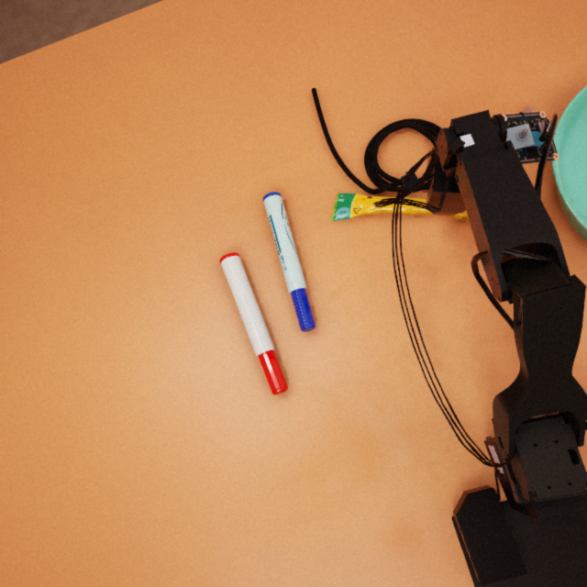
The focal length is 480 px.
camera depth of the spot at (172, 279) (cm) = 46.3
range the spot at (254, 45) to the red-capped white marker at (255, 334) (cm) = 32.0
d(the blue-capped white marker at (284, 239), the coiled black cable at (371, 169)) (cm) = 10.8
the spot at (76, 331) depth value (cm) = 46.5
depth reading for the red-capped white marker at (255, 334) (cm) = 41.7
